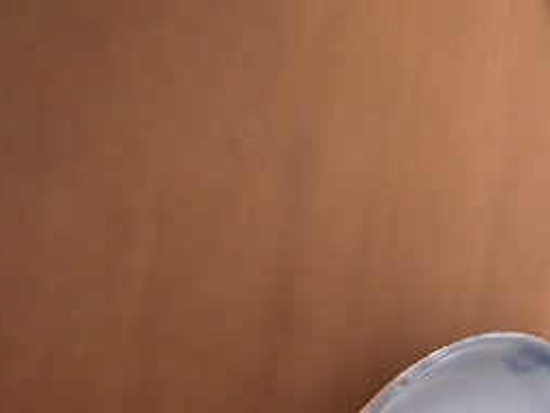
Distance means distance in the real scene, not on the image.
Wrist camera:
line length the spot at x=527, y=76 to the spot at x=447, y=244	93 mm
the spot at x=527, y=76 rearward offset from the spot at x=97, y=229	125 mm
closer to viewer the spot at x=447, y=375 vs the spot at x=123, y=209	the spot at x=123, y=209
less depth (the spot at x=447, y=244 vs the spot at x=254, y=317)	the spot at x=254, y=317
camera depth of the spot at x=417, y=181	334 mm
